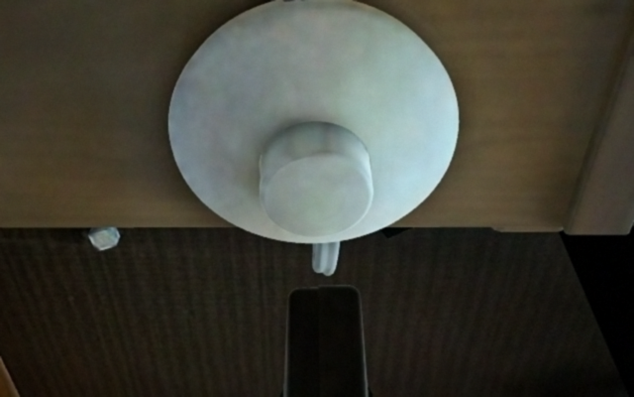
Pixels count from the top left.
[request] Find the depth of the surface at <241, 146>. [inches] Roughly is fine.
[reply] 6 in
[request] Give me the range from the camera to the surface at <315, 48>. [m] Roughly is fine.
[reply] 0.14 m
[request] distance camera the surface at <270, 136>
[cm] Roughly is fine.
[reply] 14 cm
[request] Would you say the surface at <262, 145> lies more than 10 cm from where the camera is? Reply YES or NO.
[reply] YES
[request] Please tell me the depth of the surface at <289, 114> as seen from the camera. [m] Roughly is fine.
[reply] 0.14 m
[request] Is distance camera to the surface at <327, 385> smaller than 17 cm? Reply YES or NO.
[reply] YES
